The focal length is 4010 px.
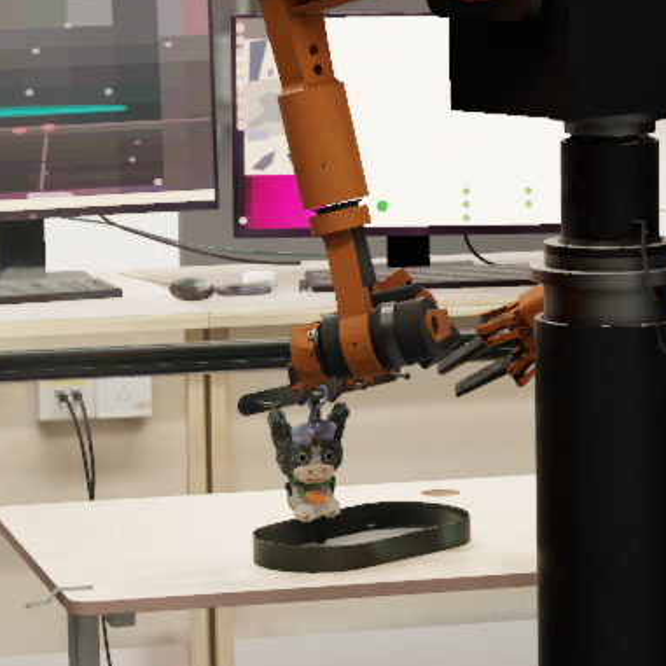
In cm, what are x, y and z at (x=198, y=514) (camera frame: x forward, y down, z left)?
(485.2, 22.0, 16.3)

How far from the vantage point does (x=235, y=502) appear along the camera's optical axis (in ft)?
16.172

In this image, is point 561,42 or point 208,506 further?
point 208,506

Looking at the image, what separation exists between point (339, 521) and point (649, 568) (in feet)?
2.311

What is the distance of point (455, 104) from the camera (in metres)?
4.035

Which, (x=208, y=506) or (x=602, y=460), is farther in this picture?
(x=208, y=506)

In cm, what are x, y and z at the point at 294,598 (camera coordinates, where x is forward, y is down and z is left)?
(440.7, 29.2, 4.2)

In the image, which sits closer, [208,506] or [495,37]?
[495,37]

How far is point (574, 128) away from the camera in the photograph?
4037mm

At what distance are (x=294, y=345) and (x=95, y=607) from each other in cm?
61.1

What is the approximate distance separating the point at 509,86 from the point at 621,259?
21.0 centimetres

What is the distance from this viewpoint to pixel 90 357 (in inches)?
218.89

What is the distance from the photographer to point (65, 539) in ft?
15.460

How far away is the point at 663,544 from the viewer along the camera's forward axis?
4.061 meters

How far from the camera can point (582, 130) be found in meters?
4.029

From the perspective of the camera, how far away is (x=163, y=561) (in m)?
4.565

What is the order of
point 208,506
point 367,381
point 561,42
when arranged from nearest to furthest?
point 561,42 < point 367,381 < point 208,506

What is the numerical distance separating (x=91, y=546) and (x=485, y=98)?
3.051 ft

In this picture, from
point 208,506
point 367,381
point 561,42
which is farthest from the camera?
point 208,506

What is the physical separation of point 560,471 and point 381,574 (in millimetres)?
467

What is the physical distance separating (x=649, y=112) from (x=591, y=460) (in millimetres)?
354

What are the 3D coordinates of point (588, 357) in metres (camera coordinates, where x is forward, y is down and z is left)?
(4.024, 0.025, -0.256)

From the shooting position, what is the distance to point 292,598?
4.406m
